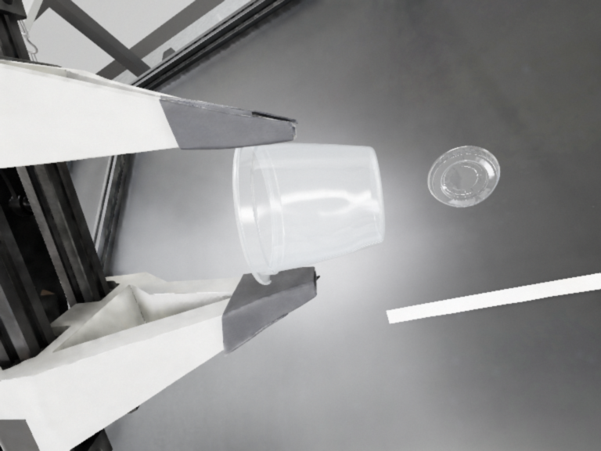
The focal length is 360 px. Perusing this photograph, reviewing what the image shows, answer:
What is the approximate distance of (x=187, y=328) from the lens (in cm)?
9.6

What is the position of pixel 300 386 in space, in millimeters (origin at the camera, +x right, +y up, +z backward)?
(0, -119, -269)

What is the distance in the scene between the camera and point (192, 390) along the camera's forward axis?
1.046 ft

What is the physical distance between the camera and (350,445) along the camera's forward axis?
0.24 m

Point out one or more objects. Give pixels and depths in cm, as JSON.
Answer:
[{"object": "clear plastic cup", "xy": [275, 191], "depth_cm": 8.8}, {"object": "cup lid", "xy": [476, 171], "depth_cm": 25.5}]

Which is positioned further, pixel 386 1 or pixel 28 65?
pixel 386 1

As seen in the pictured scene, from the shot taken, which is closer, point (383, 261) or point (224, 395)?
point (383, 261)

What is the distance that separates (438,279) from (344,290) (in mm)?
69

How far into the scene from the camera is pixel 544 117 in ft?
0.82

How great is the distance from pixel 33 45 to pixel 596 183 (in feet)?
2.17

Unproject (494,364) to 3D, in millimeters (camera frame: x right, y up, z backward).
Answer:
(114, -81, -212)

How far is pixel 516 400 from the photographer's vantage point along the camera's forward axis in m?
0.20

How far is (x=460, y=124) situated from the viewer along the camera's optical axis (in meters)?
0.28

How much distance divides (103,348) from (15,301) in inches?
1.09

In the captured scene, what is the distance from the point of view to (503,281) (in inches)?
8.89

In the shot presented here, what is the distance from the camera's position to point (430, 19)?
33.4 cm

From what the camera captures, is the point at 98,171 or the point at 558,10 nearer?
the point at 558,10

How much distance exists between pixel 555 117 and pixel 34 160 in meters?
0.29
